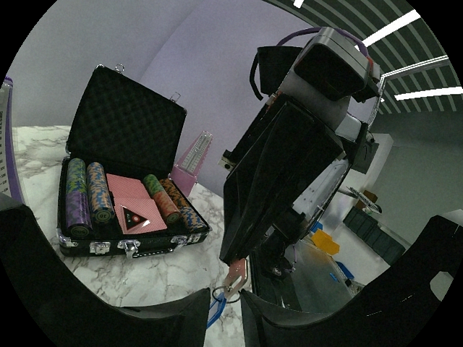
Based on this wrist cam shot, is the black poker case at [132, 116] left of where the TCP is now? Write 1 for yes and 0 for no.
1

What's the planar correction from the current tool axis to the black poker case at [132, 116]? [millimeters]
Left: 234 millimeters, up: 150 millimeters

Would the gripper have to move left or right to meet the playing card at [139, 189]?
Left

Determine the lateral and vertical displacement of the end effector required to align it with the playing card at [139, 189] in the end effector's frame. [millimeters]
Left: 198 millimeters, down: 16 millimeters

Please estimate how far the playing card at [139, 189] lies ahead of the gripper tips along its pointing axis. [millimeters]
Approximately 247 millimeters

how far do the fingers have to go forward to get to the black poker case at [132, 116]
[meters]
Approximately 0.288 meters

